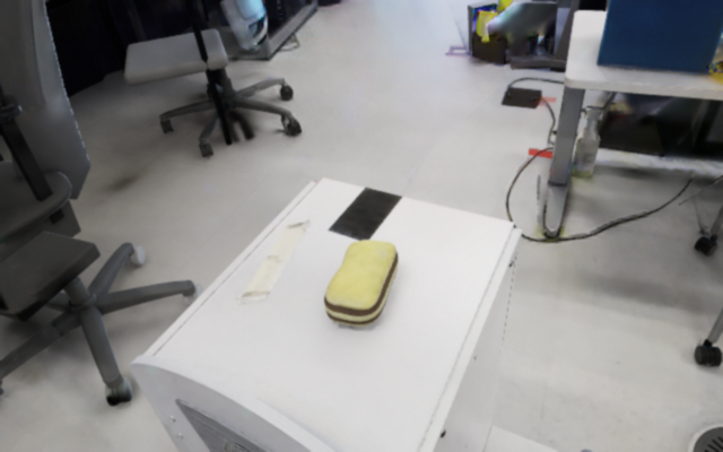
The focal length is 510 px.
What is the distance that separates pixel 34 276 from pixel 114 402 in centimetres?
47.7

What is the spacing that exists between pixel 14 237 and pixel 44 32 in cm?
47.1

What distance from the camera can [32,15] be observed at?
113.1 cm

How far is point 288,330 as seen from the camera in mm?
453

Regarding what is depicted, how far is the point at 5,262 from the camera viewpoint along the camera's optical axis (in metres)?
1.086

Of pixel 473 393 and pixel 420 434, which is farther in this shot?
pixel 473 393

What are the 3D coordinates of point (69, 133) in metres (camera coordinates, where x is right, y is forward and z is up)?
(-0.733, 1.285, 0.231)

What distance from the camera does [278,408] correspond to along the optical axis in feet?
1.294

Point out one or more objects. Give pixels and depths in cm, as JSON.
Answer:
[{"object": "grey chair", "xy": [31, 233], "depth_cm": 117.8}, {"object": "spray bottle", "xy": [582, 149], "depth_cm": 194.1}, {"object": "yellow sponge cake plushy", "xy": [366, 294], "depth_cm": 42.3}]

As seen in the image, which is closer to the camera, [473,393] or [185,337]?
[185,337]

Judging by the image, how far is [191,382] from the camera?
36.7cm

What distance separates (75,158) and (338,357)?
118.1 centimetres

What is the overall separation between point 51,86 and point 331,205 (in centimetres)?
98.4

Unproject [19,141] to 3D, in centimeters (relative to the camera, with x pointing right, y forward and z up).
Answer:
(-74.2, 111.2, 18.3)

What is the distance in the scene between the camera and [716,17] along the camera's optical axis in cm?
126.0

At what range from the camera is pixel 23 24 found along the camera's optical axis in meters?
1.124

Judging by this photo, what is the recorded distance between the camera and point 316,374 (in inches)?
16.36
